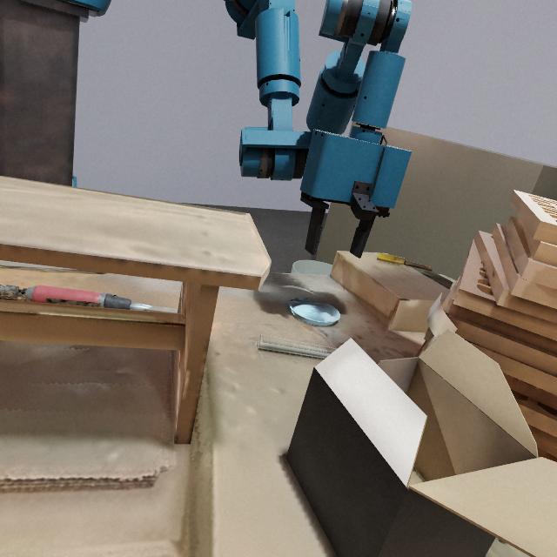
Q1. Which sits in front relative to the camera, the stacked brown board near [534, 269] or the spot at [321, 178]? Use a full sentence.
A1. Depth-wise, of the stacked brown board near [534, 269] and the spot at [321, 178], the nearer is the stacked brown board near [534, 269].

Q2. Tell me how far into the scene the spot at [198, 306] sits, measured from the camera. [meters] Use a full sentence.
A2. The depth of the spot at [198, 306] is 0.368 metres.

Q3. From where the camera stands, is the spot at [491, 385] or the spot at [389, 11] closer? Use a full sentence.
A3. Comparing the spot at [491, 385] with the spot at [389, 11], the nearer to the camera is the spot at [491, 385].

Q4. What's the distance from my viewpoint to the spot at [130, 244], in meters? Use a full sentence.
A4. From the viewpoint of this photo, the spot at [130, 244] is 0.348 metres away.

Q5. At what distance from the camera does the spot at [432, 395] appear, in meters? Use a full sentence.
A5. The estimated depth of the spot at [432, 395] from the camera is 0.433 metres.

